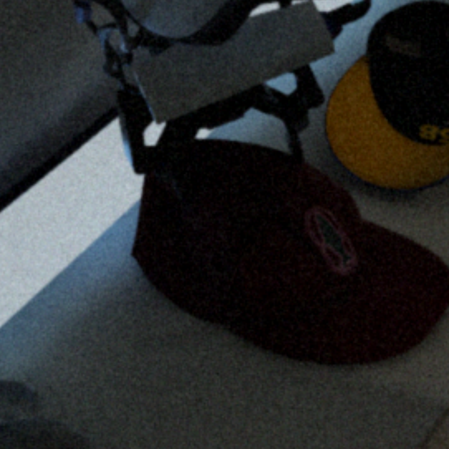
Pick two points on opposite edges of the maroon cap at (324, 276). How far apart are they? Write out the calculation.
Actual size ≈ 25.6 cm
Endpoints: (142, 185), (430, 329)
Apparent size = √((430 − 142)² + (329 − 185)²) = 322 px
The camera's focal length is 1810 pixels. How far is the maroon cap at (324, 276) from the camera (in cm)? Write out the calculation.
Distance from the camera = focal length × actual size / apparent size = 1810 × 25.6 / 322 = 143.9 cm
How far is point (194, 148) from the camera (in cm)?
138.7
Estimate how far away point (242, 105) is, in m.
1.339
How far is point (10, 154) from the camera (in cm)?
143.6
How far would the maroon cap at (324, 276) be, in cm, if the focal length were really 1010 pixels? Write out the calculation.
Distance from the camera = focal length × actual size / apparent size = 1010 × 25.6 / 322 = 80.3 cm
